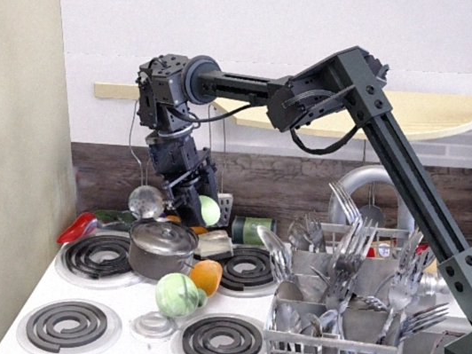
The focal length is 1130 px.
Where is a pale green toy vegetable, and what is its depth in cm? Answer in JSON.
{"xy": [169, 291], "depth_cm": 135.8}
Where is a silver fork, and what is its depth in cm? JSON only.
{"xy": [403, 326], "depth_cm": 110.5}
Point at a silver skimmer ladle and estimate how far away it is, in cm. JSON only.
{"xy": [149, 198], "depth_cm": 153.6}
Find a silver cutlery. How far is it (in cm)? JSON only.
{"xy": [343, 263], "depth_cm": 120.5}
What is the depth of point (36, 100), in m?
1.415
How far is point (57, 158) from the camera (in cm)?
150.9
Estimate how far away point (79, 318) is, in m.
1.373
